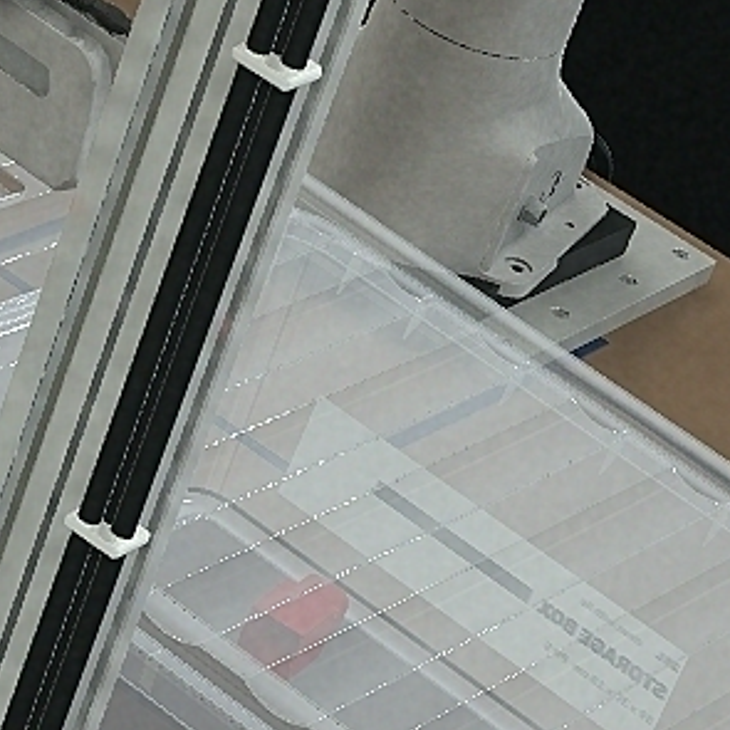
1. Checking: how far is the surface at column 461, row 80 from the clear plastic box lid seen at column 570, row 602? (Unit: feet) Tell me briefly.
approx 1.8 feet
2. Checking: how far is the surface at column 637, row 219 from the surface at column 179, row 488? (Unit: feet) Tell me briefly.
approx 4.1 feet
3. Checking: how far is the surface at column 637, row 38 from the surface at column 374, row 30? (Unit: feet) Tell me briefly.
approx 2.6 feet
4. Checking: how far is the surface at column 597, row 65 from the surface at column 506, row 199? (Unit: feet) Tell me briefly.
approx 2.6 feet
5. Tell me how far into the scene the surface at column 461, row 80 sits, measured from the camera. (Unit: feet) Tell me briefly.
Approximately 8.0 feet.
